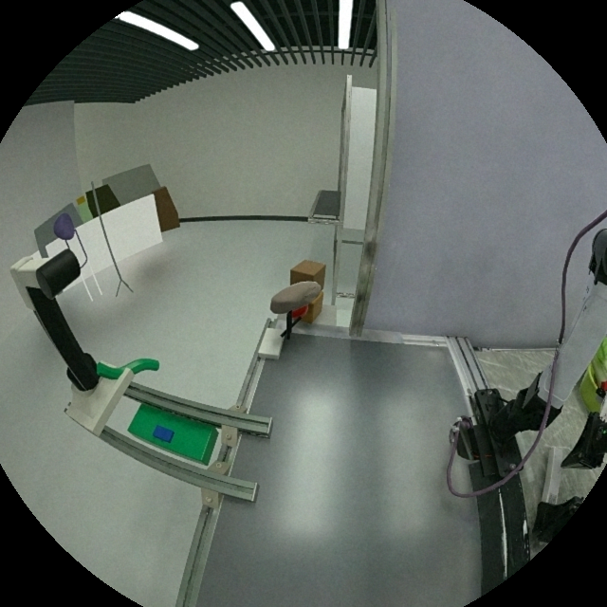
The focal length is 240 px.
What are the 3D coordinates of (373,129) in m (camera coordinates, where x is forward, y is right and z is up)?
(1.088, 0.411, 1.026)

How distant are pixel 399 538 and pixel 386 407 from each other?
246 mm

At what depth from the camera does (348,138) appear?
1151 millimetres

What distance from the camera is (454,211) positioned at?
1.206 feet

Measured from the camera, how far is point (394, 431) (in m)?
0.357

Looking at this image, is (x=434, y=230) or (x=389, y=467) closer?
(x=389, y=467)

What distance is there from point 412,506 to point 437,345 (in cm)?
39.0

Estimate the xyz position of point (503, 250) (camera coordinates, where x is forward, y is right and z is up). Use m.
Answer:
(0.388, 0.448, 0.118)

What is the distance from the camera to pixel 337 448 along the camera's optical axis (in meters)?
0.337

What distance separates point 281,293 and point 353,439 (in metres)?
0.299

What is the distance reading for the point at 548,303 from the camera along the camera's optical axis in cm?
43.3

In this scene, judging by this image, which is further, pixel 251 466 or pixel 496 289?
pixel 496 289

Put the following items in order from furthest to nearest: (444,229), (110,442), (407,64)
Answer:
(444,229)
(110,442)
(407,64)

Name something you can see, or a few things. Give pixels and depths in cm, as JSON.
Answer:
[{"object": "brown box", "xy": [303, 280], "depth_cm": 53.6}]

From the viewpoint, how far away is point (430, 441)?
0.331 metres

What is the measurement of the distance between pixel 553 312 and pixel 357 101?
4.620 ft

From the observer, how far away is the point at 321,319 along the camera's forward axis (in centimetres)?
61.4

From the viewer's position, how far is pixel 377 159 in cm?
32.7
